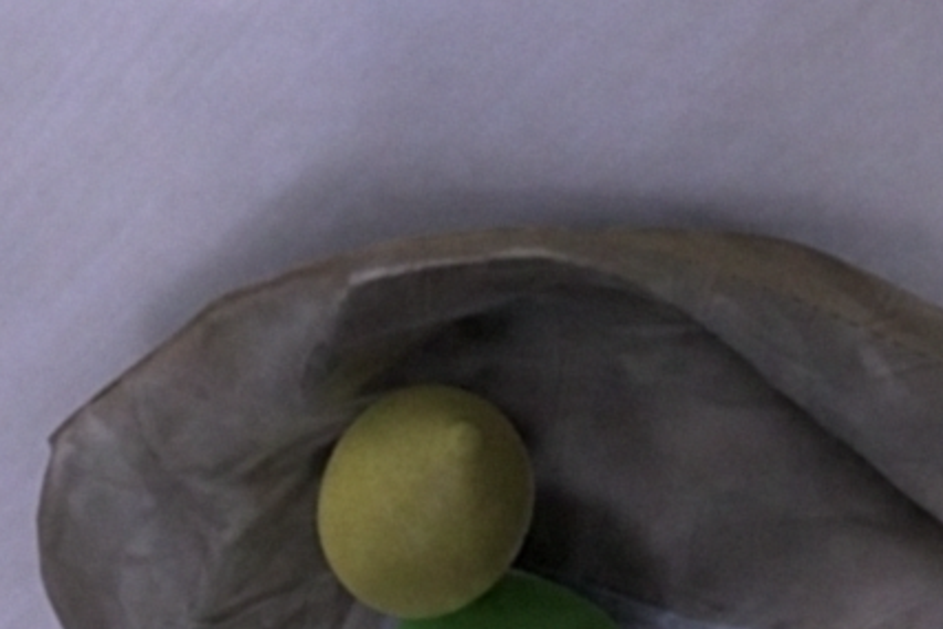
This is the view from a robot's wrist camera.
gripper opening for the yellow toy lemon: 35 mm
